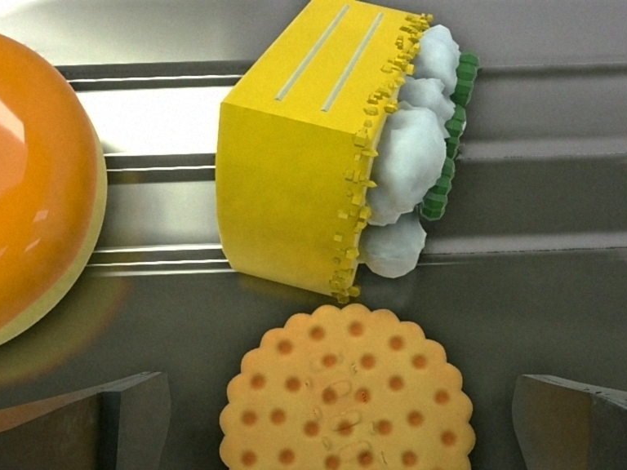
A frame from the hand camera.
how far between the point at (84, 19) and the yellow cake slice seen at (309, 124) about 90 mm
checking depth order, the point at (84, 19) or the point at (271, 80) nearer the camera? the point at (271, 80)
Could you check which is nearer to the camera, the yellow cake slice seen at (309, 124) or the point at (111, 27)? the yellow cake slice seen at (309, 124)
